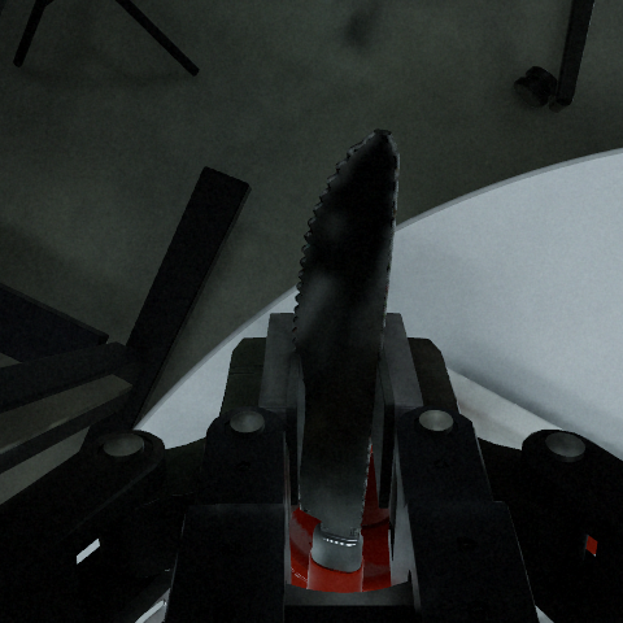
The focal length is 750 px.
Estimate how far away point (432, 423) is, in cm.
11.3
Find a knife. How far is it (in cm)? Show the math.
Pixel: (338, 425)
Edge pixels: (300, 355), (378, 362)
Size in the image = √((378 − 300)² + (362 − 355)²) = 78 px
Actual size ≈ 1.5 cm
Depth = focal length × actual size / size in the image = 750 × 1.5 / 78 = 14.4 cm
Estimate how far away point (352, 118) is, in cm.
111.0
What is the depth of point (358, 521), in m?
0.175
